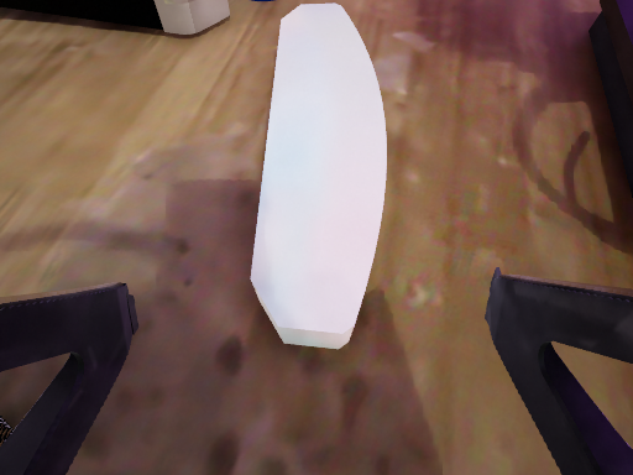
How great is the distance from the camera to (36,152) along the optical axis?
19.0 centimetres

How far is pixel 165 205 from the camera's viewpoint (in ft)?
0.566

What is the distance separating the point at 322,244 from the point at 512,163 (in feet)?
0.410

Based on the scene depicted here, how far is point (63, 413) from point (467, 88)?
9.67 inches

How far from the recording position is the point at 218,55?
23.5 cm

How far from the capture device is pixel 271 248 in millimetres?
132

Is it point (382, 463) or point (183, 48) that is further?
point (183, 48)

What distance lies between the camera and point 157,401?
0.421 ft

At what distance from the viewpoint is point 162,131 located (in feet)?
0.652

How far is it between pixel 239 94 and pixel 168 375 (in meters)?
0.164

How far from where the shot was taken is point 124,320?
0.253 ft

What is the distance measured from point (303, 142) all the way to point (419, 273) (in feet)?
0.262

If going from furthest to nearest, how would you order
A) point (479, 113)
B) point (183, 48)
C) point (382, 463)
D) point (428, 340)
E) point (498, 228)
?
point (183, 48)
point (479, 113)
point (498, 228)
point (428, 340)
point (382, 463)

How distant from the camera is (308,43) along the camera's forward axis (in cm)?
19.9

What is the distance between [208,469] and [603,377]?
15.1 centimetres

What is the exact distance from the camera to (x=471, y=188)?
7.03 inches

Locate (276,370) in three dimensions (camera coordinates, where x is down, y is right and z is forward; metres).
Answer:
(0.052, -0.016, 0.134)

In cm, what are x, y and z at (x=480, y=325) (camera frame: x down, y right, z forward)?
(3.7, 6.8, 14.3)

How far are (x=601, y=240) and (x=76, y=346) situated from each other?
20.6 centimetres

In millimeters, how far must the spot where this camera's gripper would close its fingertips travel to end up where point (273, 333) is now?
66

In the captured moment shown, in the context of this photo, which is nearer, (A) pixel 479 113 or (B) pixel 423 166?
(B) pixel 423 166

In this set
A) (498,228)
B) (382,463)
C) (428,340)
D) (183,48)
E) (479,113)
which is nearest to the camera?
(382,463)

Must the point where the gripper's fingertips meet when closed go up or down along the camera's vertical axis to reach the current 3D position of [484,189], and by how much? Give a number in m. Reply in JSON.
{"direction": "up", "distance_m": 0.040}

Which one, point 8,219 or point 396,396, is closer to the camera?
point 396,396

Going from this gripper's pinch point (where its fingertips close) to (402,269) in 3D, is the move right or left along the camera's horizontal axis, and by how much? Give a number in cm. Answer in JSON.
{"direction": "right", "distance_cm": 4.0}

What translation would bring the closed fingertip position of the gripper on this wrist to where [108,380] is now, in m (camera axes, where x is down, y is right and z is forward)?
(0.014, -0.042, -0.011)

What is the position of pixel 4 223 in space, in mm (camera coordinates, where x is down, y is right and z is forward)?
(-7, -151, 167)
